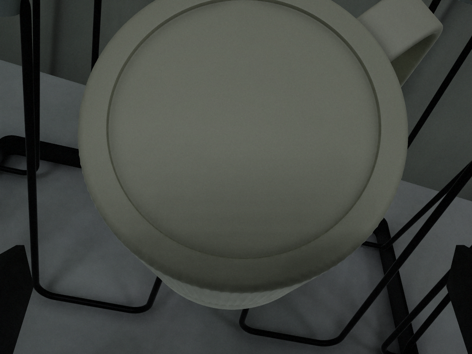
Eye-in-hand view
required end effector move to reach the cream mug at x=274, y=147:
right by 0.3 in; up by 0.5 in; forward by 1.2 in
tip-to-black wire cup rack at x=32, y=121 offset:
left by 2.5 in; up by 0.2 in; forward by 2.7 in
side offset from the jaws to the point at x=144, y=56:
left by 0.9 in
fingertips to the point at x=368, y=220:
1.4 in
the point at x=144, y=56 above/below tool axis (wrist cam):
up by 1.2 in
the point at x=144, y=56 distance along gripper axis:
1.8 in
